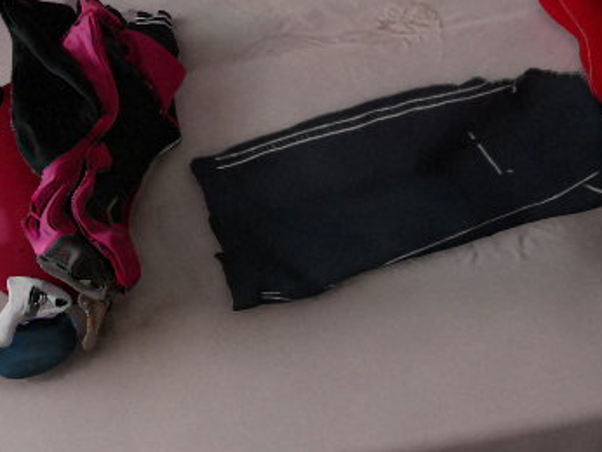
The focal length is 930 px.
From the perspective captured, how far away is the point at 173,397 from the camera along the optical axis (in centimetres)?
119.1

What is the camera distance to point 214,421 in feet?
3.86

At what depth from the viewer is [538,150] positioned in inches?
56.11

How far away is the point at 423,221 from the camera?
134.5cm

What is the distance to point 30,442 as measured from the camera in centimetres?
115.4

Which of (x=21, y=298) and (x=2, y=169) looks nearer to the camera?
(x=21, y=298)

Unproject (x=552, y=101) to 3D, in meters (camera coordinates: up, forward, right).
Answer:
(0.193, 1.479, 0.381)

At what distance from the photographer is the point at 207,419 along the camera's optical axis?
117.6cm

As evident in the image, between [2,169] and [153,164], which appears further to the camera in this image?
[153,164]

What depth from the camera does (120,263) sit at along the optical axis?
3.942 feet

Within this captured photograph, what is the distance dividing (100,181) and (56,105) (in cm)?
13.4

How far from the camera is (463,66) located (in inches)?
60.45

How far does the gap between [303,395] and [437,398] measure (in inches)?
6.45

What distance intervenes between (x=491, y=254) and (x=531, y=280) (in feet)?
0.20

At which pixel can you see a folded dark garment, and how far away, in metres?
(267,199), 1.365 metres

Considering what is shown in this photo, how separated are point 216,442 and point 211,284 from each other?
0.22m

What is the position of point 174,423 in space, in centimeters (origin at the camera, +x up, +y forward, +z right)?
(-24.4, 117.2, -15.8)

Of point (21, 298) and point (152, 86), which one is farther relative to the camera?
point (152, 86)
